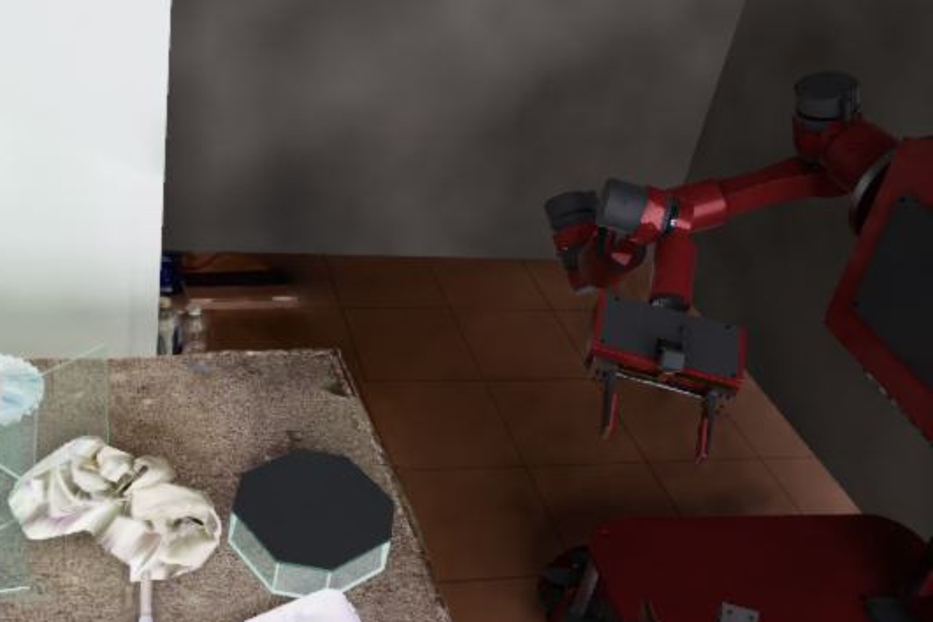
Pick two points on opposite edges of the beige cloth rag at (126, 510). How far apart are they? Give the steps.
Real size ≈ 16.8 cm
Edge pixels: (44, 476), (214, 548)
Size in the image = √((214 − 44)² + (548 − 476)²) = 185 px
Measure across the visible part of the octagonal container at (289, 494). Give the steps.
Real size ≈ 14.7 cm
Edge pixels: (231, 510), (391, 539)
Size in the image = √((391 − 231)² + (539 − 510)²) = 163 px
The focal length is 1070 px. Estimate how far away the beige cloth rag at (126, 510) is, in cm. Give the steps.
Distance from the camera = focal length × real size / size in the image = 1070 × 16.8 / 185 = 97.2 cm
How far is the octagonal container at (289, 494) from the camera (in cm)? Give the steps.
Distance from the camera = focal length × real size / size in the image = 1070 × 14.7 / 163 = 96.5 cm
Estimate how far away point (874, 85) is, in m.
2.335
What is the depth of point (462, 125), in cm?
279.6
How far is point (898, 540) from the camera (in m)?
1.754
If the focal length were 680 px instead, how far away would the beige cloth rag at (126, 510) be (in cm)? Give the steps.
Distance from the camera = focal length × real size / size in the image = 680 × 16.8 / 185 = 61.8 cm
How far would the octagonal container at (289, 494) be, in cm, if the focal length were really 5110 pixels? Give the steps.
Distance from the camera = focal length × real size / size in the image = 5110 × 14.7 / 163 = 460.8 cm
